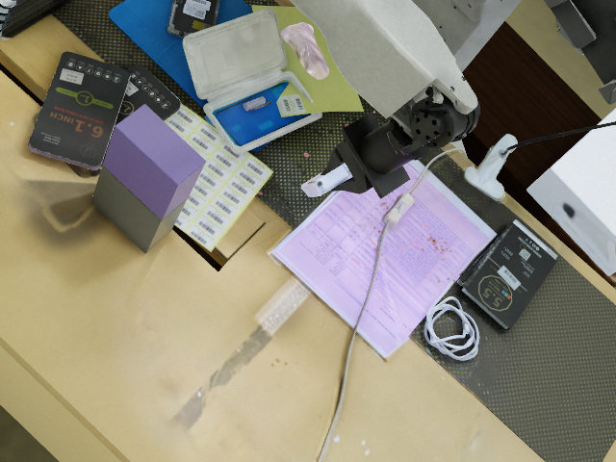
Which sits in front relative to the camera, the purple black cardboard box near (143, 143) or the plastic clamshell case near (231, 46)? The purple black cardboard box
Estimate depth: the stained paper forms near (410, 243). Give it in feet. Roughly 4.4 feet
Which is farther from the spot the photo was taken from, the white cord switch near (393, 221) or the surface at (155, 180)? The white cord switch near (393, 221)
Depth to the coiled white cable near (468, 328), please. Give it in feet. Roughly 4.2 feet
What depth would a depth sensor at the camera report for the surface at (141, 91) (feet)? Roughly 4.2 feet
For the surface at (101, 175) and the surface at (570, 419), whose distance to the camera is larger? The surface at (570, 419)
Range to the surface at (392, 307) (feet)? Roughly 4.2 feet
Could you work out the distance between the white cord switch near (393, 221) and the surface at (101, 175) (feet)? Roughly 1.4 feet
